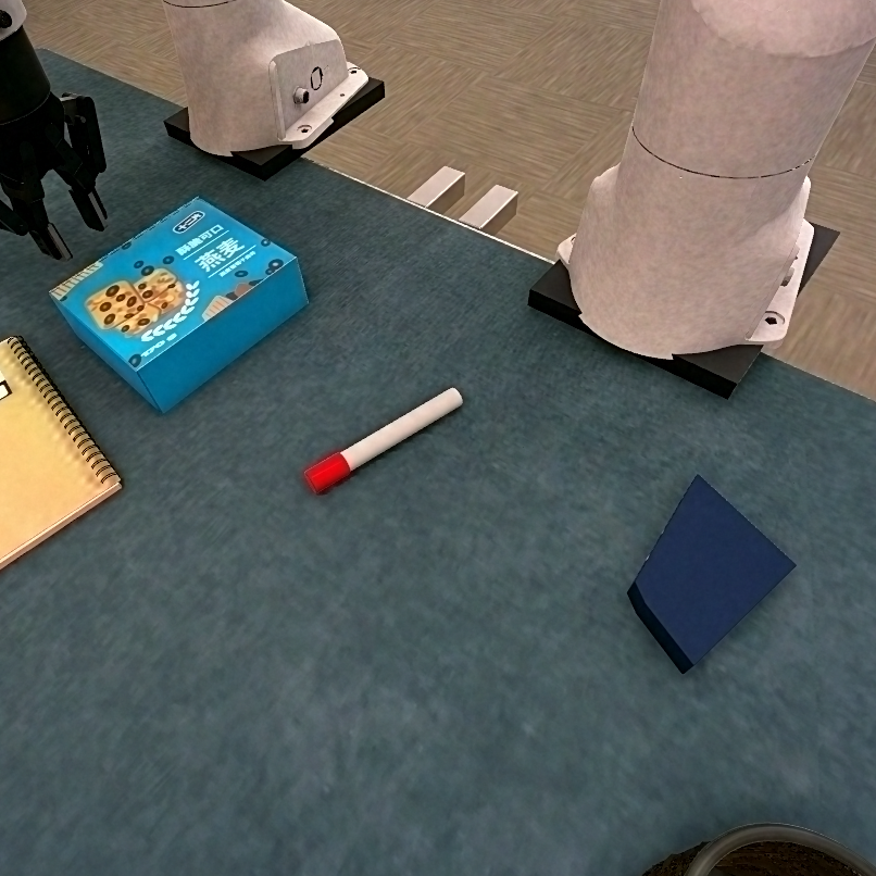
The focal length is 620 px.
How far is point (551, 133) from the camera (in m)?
1.98
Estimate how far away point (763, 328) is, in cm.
46.4
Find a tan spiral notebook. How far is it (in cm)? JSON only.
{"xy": [30, 468], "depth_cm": 47.4}
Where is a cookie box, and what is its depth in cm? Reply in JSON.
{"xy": [224, 286], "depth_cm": 50.4}
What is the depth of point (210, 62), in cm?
62.0
